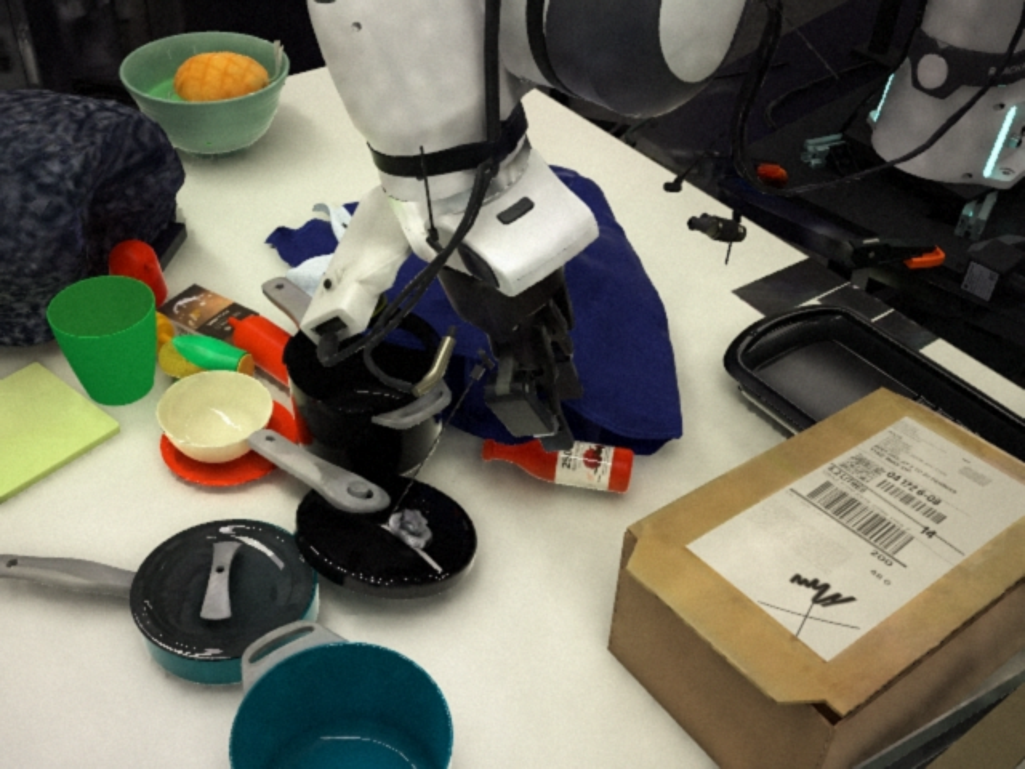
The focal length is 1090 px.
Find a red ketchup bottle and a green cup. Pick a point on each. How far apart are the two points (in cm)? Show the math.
Red ketchup bottle: pixel (596, 458), depth ≈ 78.3 cm
Green cup: pixel (122, 370), depth ≈ 81.6 cm
Gap in the image plane ≈ 35.8 cm
Depth gap = 81.6 - 78.3 = 3.3 cm
Total distance = √(gap in the image plane² + depth gap²) = √(35.8² + 3.3²) = 36.0 cm
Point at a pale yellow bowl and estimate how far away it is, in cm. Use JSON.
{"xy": [217, 428], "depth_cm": 82.7}
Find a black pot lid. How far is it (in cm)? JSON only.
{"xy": [330, 521], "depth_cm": 71.4}
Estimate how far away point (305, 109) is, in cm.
123.1
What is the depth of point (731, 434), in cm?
85.5
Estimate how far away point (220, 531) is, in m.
0.715
